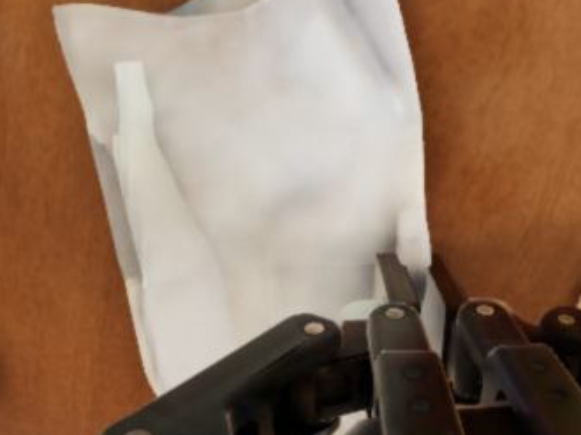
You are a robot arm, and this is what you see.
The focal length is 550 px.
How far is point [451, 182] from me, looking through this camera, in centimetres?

About 18.2 centimetres

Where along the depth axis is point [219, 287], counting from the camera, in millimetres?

About 171 millimetres

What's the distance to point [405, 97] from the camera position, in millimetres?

About 151 millimetres

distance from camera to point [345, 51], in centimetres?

About 14.2 centimetres

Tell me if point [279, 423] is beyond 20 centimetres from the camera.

No

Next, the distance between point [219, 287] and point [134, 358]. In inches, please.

About 3.1 inches

